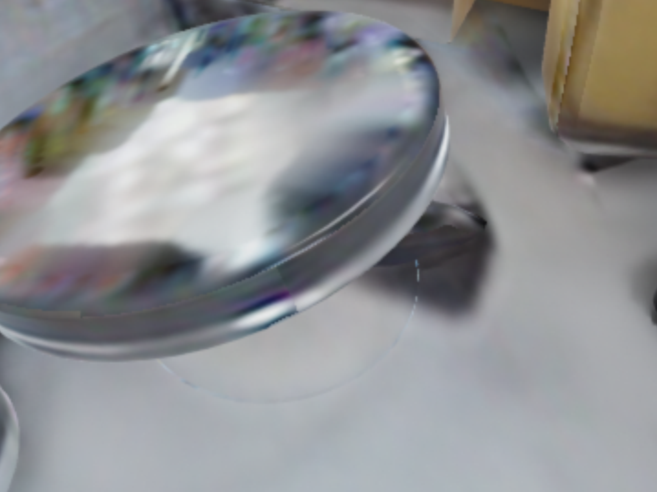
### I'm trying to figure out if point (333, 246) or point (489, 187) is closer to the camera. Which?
point (333, 246)

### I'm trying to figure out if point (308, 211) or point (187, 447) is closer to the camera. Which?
point (308, 211)

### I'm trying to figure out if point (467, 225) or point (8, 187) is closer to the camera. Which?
point (8, 187)

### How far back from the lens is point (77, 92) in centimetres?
Point (77, 92) sits about 18.6 centimetres away.

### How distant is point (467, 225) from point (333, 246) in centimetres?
roughly 8.3 centimetres

